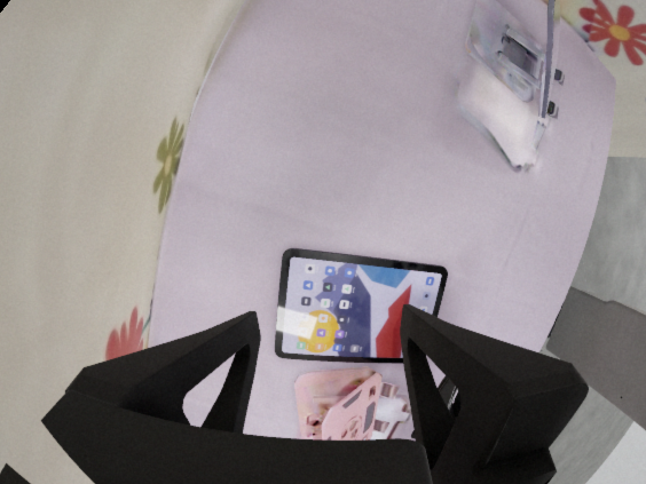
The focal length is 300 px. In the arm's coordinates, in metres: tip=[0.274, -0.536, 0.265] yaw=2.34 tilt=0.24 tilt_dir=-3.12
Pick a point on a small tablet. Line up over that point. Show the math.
Small tablet: pixel (357, 288)
Where the gripper would land: (307, 237)
Error right in the picture ≈ 0.057 m
Error up in the picture ≈ -0.061 m
Picture right, in the arm's axes = (cos(yaw), sin(yaw)) = (cos(2.34), sin(2.34)) = (-0.696, 0.718)
Picture up, in the arm's axes = (-sin(yaw), cos(yaw)) = (-0.718, -0.696)
Move = error right · picture right + error up · picture up = 0.057 · (-0.696, 0.718) + (-0.061) · (-0.718, -0.696) = (0.004, 0.083) m
New position = tip + move = (0.274, -0.536) + (0.004, 0.083) = (0.278, -0.453) m
Distance to move = √(0.004² + 0.083²) = 0.083 m
Lined up already (within 0.02 m)? 0.083 ≥ 0.02, so no
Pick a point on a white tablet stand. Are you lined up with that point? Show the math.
White tablet stand: pixel (491, 39)
Where the gripper would land: (307, 237)
Error right in the picture ≈ 0.244 m
Error up in the picture ≈ 0.279 m
Picture right, in the arm's axes = (cos(yaw), sin(yaw)) = (cos(2.34), sin(2.34)) = (-0.696, 0.718)
Picture up, in the arm's axes = (-sin(yaw), cos(yaw)) = (-0.718, -0.696)
Move = error right · picture right + error up · picture up = 0.244 · (-0.696, 0.718) + 0.279 · (-0.718, -0.696) = (-0.370, -0.019) m
New position = tip + move = (0.274, -0.536) + (-0.370, -0.019) = (-0.096, -0.555) m
Distance to move = √((-0.370)² + (-0.019)²) = 0.370 m
Lined up (within 0.02 m)? 0.370 ≥ 0.02, so no
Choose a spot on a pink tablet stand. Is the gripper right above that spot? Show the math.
Pink tablet stand: pixel (330, 403)
Where the gripper would land: (307, 237)
Error right in the picture ≈ 0.021 m
Error up in the picture ≈ -0.223 m
Picture right, in the arm's axes = (cos(yaw), sin(yaw)) = (cos(2.34), sin(2.34)) = (-0.696, 0.718)
Picture up, in the arm's axes = (-sin(yaw), cos(yaw)) = (-0.718, -0.696)
Move = error right · picture right + error up · picture up = 0.021 · (-0.696, 0.718) + (-0.223) · (-0.718, -0.696) = (0.145, 0.170) m
New position = tip + move = (0.274, -0.536) + (0.145, 0.170) = (0.419, -0.366) m
Distance to move = √(0.145² + 0.170²) = 0.223 m
Lined up (within 0.02 m)? 0.223 ≥ 0.02, so no
